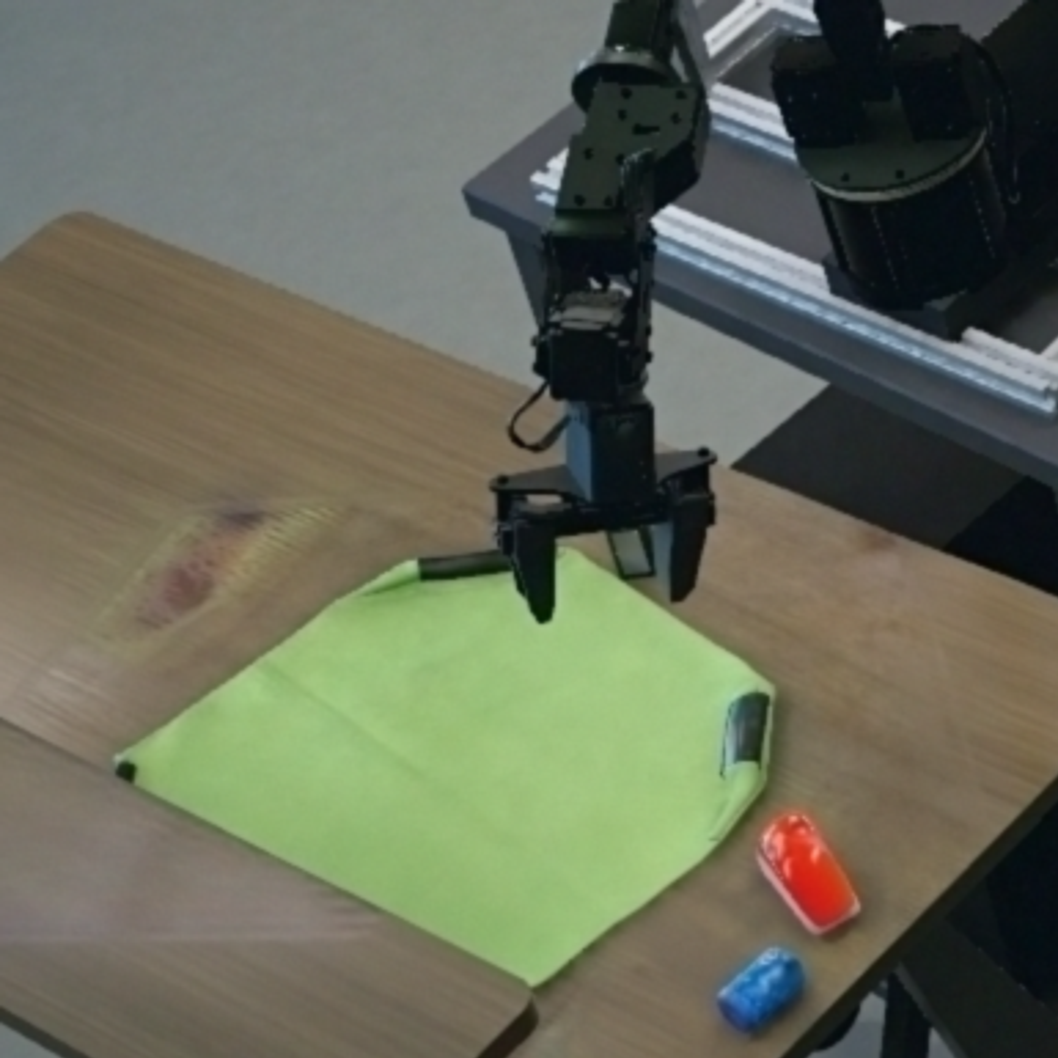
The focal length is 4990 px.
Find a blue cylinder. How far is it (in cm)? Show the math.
Pixel: (776, 965)
Opposite edges: (728, 1019), (796, 957)
Span in the image = sqrt((796 - 728)**2 + (1019 - 957)**2) = 92 px
Actual span ~ 4.0 cm
Depth = focal length * actual span / span in the image = 4990 * 4.0 / 92 = 217.0 cm
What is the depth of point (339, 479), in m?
2.54
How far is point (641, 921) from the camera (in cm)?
225.0
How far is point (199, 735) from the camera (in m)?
2.41
